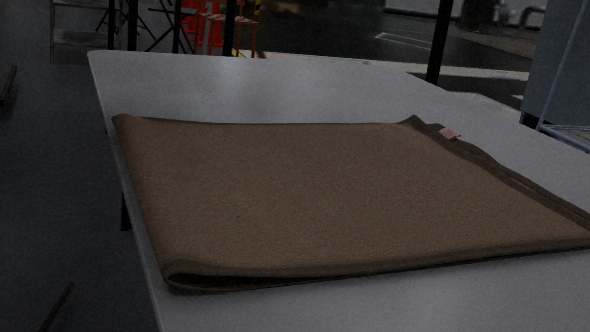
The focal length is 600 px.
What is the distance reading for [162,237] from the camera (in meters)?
0.386

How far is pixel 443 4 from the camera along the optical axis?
235.0 centimetres

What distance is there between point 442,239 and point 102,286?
151.3 centimetres

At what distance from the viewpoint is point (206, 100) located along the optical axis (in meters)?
0.797

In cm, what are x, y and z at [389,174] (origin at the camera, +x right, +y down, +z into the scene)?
(9.3, 0.8, 58.5)

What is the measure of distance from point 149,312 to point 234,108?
107.8 centimetres

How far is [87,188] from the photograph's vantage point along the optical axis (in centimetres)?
242.4

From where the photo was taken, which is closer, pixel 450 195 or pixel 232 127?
pixel 450 195

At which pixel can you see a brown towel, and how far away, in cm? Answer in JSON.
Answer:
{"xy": [253, 219], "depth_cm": 45.3}

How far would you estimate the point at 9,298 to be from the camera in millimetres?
1669

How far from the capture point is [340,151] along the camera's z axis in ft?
2.072

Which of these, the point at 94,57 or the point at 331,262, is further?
the point at 94,57

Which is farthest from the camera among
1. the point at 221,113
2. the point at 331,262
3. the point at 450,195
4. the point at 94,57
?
the point at 94,57

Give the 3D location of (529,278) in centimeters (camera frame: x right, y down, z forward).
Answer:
(17.3, 8.3, 43.4)

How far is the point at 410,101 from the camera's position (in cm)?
94.3

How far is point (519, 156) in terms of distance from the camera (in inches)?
28.64

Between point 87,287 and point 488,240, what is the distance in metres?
1.531

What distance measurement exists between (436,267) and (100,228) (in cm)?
186.5
